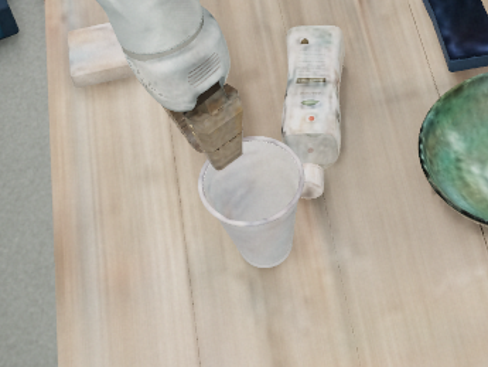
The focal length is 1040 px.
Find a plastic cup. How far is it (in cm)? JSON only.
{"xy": [273, 172], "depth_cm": 105.7}
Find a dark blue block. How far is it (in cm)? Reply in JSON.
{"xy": [474, 29], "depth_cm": 119.9}
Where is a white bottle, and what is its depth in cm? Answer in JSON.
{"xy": [313, 82], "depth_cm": 114.8}
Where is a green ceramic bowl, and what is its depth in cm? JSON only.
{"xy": [480, 153], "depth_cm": 113.0}
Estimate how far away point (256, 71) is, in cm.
124.4
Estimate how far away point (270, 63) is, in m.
1.25
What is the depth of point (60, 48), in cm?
130.4
